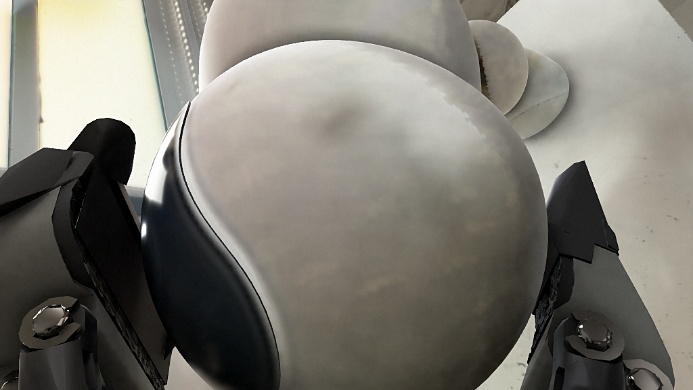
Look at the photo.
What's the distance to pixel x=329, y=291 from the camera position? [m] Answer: approximately 0.074 meters
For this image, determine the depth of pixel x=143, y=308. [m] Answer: approximately 0.112 meters
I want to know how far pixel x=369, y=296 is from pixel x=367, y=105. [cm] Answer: approximately 2.9 centimeters
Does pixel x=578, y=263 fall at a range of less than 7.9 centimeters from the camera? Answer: no
